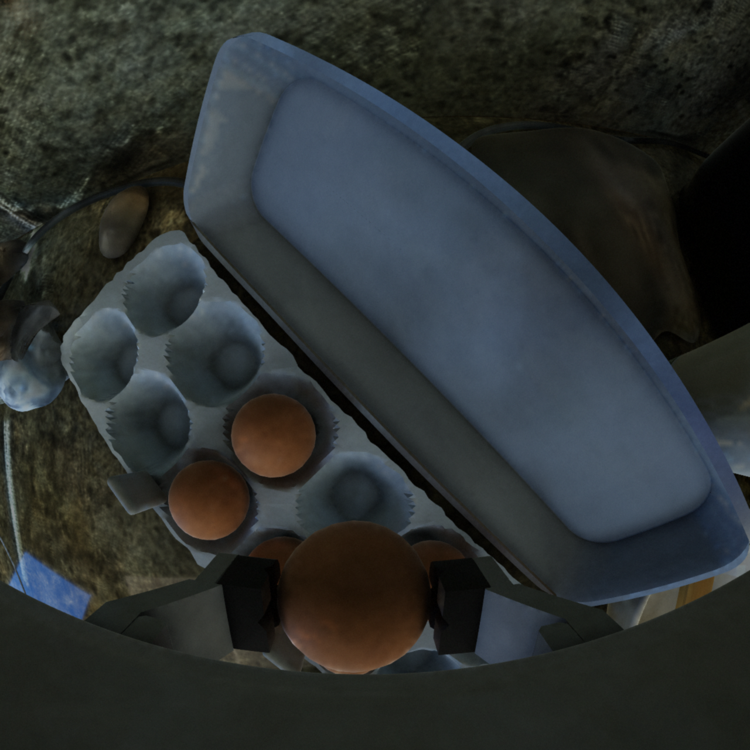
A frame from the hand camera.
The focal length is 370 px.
Shift needed to aim at the egg carton at column 419, row 265, excluding any forward motion? Answer in a sentence. In the wrist camera view, aligning the jaws with the egg carton at column 419, row 265 takes a move of 25 mm right and 97 mm up.
